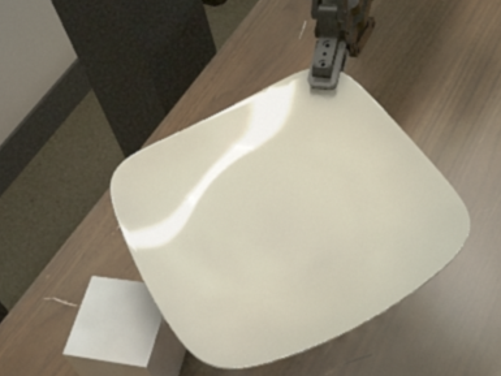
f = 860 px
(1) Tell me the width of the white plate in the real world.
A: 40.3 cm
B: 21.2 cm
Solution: B
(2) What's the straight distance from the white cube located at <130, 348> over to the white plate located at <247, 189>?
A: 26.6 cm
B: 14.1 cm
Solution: B
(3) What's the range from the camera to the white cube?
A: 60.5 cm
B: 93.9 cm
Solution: A
